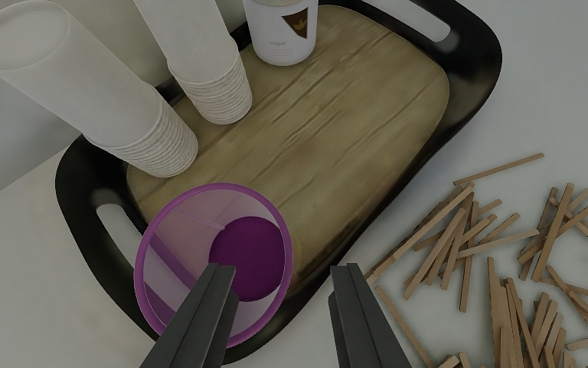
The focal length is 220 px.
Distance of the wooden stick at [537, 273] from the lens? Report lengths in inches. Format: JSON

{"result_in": 7.8}

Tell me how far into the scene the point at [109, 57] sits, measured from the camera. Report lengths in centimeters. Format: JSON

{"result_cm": 14.5}

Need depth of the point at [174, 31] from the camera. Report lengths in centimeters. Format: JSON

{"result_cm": 16.1}

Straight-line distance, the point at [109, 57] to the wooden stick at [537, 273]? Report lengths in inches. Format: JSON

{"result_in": 14.9}

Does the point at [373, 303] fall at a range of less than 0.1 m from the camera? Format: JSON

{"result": true}

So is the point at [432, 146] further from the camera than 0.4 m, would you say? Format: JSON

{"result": false}

